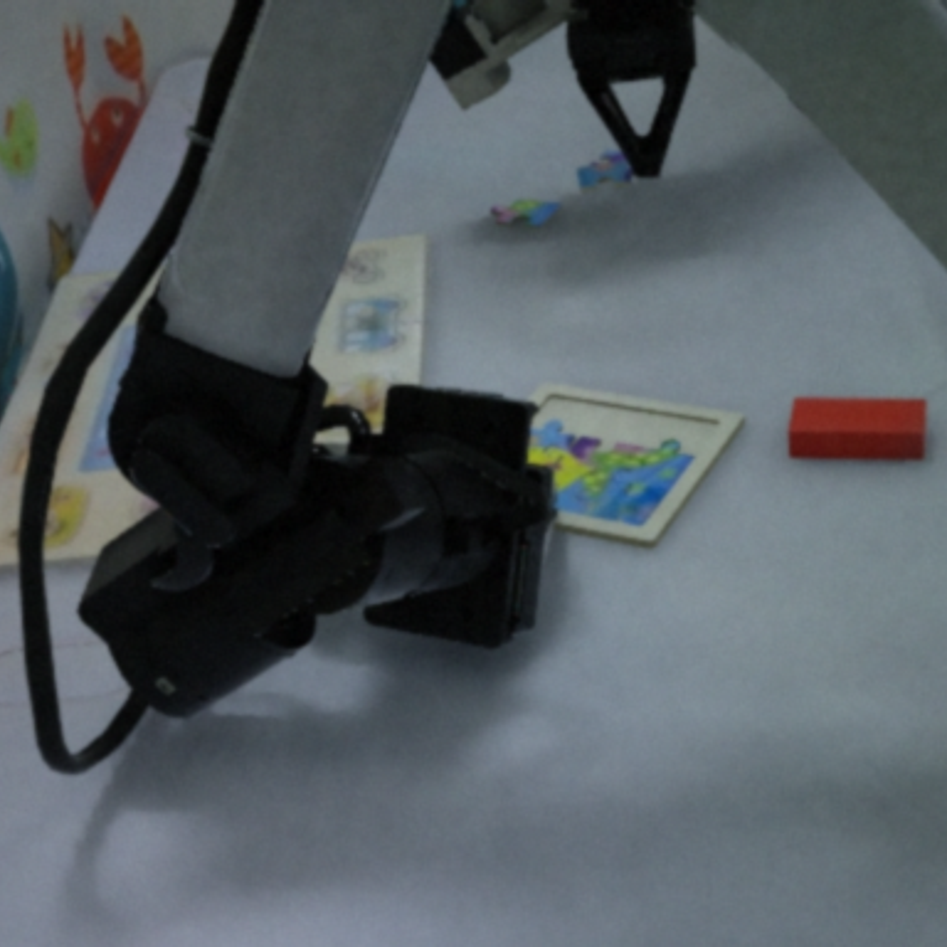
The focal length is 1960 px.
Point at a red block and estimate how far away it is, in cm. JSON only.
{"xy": [837, 437], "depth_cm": 88.6}
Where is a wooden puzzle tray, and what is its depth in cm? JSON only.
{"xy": [575, 410], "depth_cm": 95.5}
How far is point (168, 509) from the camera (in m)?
0.662
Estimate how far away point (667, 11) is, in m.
1.032
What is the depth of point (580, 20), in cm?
103.8
